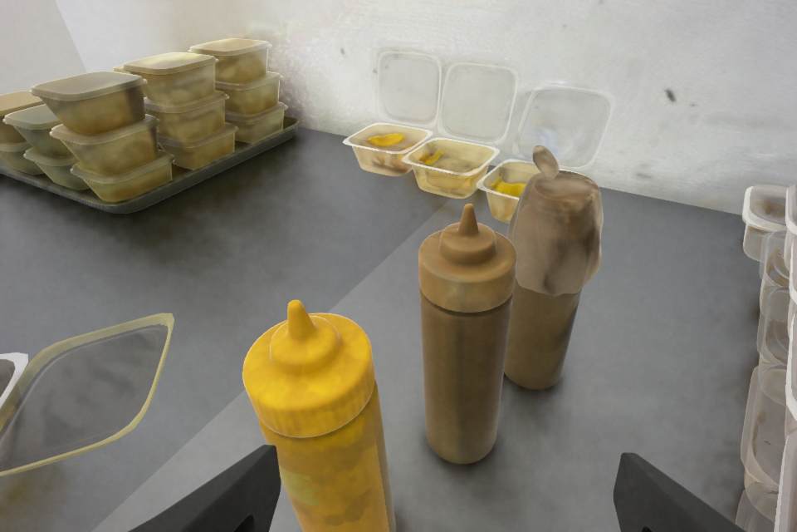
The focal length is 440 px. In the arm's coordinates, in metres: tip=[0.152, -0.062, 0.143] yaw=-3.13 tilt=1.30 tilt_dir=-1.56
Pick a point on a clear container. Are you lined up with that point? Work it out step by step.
Clear container: at (110, 394)
Going straight down, the gripper lands: below the image
Offset right in the image ~ -0.247 m
Offset up in the image ~ 0.135 m
Image right, in the arm's axes = (cos(yaw), sin(yaw)) = (cos(-3.13), sin(-3.13)) = (-1.000, -0.012)
Image up, in the arm's axes = (-sin(yaw), cos(yaw)) = (0.012, -1.000)
Move = offset right * image right + offset up * image up = -0.247 * (-1.000, -0.012) + 0.135 * (0.012, -1.000) = (0.249, -0.132) m
New position = tip + move = (0.152, -0.062) + (0.249, -0.132) = (0.401, -0.194) m
Distance to move = sqrt(0.249**2 + (-0.132)**2) = 0.282 m
Lined up (within 0.02 m)? 0.282 >= 0.02, so no
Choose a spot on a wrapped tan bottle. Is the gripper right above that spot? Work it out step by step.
Wrapped tan bottle: at (571, 240)
Going straight down, the gripper lands: below the image
Offset right in the image ~ 0.080 m
Offset up in the image ~ 0.195 m
Image right, in the arm's axes = (cos(yaw), sin(yaw)) = (cos(-3.13), sin(-3.13)) = (-1.000, -0.012)
Image up, in the arm's axes = (-sin(yaw), cos(yaw)) = (0.012, -1.000)
Move = offset right * image right + offset up * image up = 0.080 * (-1.000, -0.012) + 0.195 * (0.012, -1.000) = (-0.078, -0.196) m
New position = tip + move = (0.152, -0.062) + (-0.078, -0.196) = (0.074, -0.258) m
Distance to move = sqrt((-0.078)**2 + (-0.196)**2) = 0.211 m
Lined up (within 0.02 m)? 0.211 >= 0.02, so no
